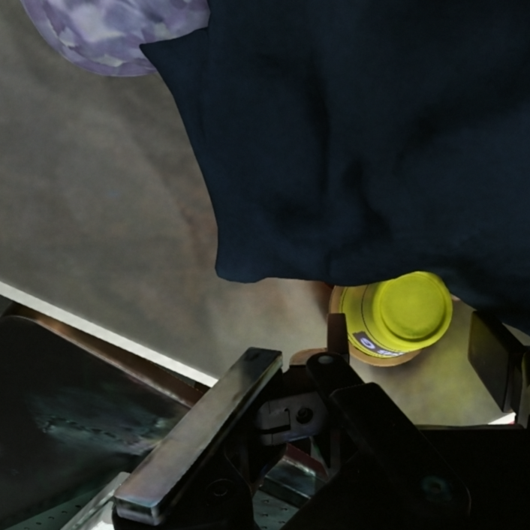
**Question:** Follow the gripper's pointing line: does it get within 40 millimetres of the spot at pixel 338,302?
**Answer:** Yep

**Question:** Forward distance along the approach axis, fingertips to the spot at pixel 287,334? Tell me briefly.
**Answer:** About 18 millimetres along the axis.

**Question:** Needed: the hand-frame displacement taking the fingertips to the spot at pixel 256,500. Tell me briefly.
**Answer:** Looks like 100 millimetres left, 245 millimetres down and 155 millimetres forward.

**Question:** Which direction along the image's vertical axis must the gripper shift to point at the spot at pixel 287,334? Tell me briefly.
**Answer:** Looks like down.

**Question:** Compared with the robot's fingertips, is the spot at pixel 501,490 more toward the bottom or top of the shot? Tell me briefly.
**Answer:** The spot at pixel 501,490 is closer to the bottom edge than the robot's fingertips.

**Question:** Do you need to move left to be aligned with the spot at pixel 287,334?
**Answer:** Yep

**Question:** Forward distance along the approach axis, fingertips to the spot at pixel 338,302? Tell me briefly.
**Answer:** About 42 millimetres.

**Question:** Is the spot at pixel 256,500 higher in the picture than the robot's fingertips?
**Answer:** Nope.

